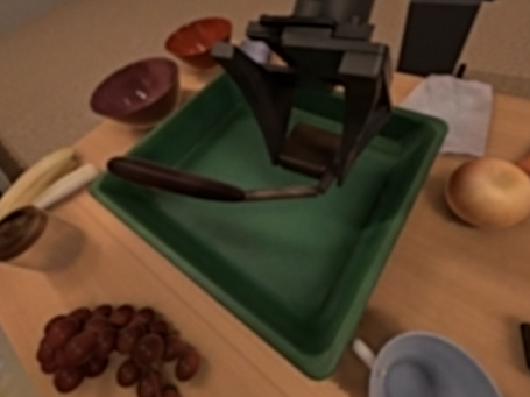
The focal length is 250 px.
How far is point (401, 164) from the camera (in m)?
0.303
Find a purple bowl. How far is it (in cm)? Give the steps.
Position in the image: (117, 96)
Edges: (92, 92), (180, 92)
Size in pixels = 180 − 92 = 88 px
Actual size ≈ 15.4 cm
Depth = focal length × actual size ÷ size in pixels = 250 × 15.4 ÷ 88 = 43.8 cm
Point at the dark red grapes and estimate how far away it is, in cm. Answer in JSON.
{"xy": [61, 347], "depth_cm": 22.5}
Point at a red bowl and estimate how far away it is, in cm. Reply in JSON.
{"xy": [195, 34], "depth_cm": 56.3}
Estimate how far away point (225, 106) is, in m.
0.427
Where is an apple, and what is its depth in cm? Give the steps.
Position in the image: (490, 193)
Edges: (490, 158), (490, 227)
Size in pixels = 227 − 158 = 69 px
Actual size ≈ 6.6 cm
Depth = focal length × actual size ÷ size in pixels = 250 × 6.6 ÷ 69 = 23.9 cm
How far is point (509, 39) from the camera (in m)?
1.116
